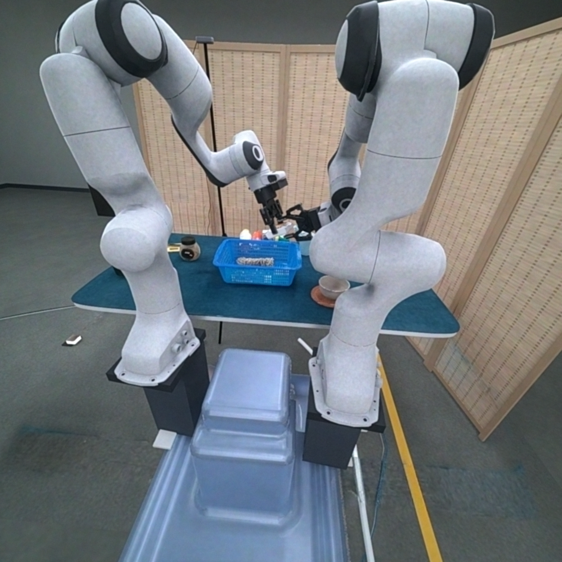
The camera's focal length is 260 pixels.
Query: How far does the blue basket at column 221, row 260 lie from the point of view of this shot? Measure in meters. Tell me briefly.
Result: Approximately 1.083m.
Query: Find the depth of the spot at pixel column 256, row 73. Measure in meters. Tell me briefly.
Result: It's roughly 1.574m from the lens.
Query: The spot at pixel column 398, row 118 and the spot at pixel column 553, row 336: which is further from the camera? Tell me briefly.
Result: I think the spot at pixel column 553, row 336.
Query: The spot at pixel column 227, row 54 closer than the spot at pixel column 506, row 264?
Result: no
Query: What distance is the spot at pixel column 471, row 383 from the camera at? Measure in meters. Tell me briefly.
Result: The spot at pixel column 471, row 383 sits about 1.407m away.
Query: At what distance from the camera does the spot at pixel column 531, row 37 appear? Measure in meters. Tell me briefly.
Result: Its depth is about 1.075m.
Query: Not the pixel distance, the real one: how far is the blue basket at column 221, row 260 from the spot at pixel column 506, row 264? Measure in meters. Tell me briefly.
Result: ~1.300m
